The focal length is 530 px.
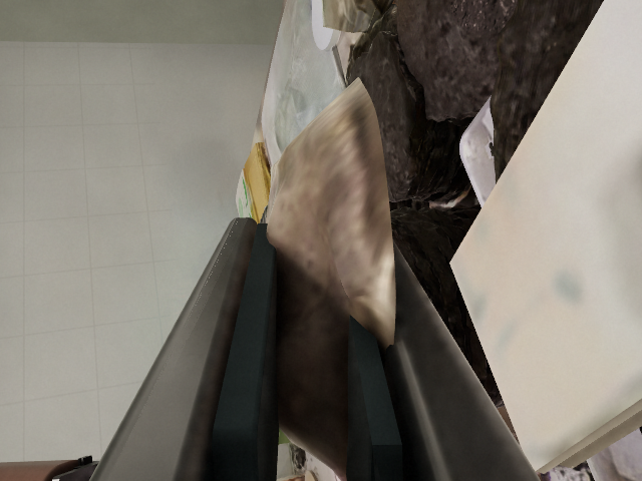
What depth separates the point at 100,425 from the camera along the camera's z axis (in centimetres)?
153.8

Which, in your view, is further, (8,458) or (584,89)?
(8,458)

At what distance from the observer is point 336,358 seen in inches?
2.20

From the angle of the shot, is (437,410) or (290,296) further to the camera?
(290,296)

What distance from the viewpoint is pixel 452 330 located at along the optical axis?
1.341 ft

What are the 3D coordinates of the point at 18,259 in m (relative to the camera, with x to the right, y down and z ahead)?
(-0.979, 0.060, 1.701)

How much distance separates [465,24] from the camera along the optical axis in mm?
468

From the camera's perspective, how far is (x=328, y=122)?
0.064 m

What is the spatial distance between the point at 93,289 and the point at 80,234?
20.6 cm

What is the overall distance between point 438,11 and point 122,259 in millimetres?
1527

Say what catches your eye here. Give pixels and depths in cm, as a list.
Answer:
- dark seaweed disc (434, 287): 41.3 cm

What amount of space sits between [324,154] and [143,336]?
1751 millimetres

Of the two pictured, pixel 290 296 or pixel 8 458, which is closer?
pixel 290 296

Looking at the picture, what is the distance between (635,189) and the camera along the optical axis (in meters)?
0.120

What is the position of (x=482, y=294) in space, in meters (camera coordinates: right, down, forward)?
(0.053, 0.018, 0.178)

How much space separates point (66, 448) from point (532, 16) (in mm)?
1667

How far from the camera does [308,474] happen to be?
1405mm

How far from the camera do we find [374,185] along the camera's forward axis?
0.162ft
